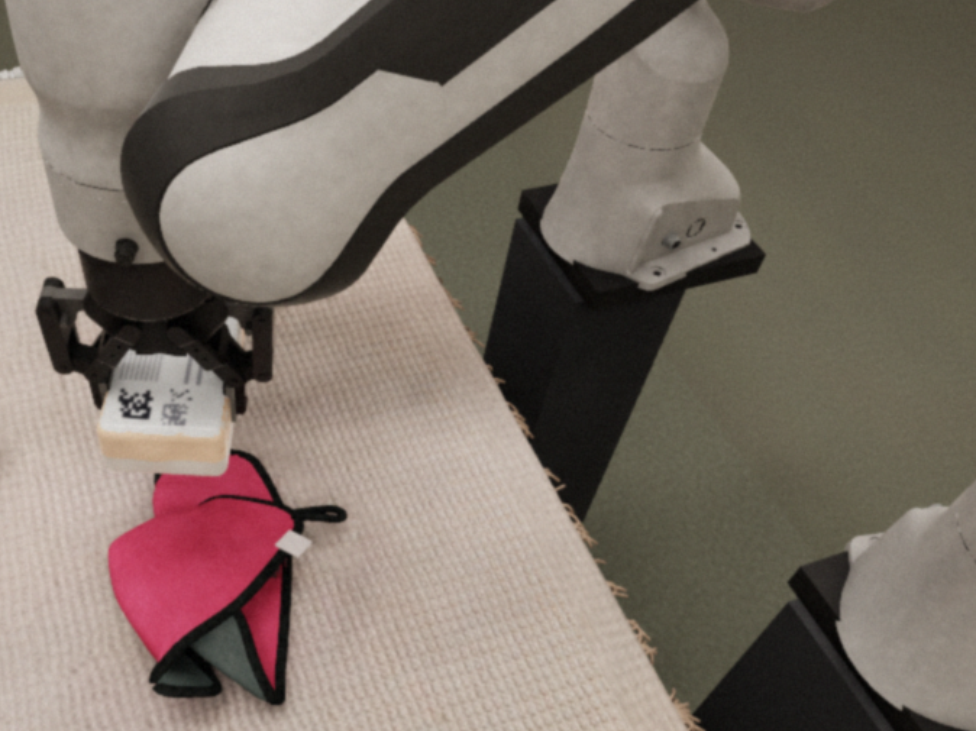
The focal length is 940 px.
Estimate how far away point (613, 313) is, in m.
1.000
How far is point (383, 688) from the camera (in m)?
0.672
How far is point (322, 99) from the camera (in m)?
0.304
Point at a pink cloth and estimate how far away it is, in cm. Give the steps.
Pixel: (236, 595)
Opposite edges: (112, 542), (290, 603)
Size in the image = √((290 − 112)² + (603 − 542)²) = 188 px
Real size ≈ 13.8 cm
Depth = focal length × real size ÷ size in the image = 940 × 13.8 ÷ 188 = 69.0 cm
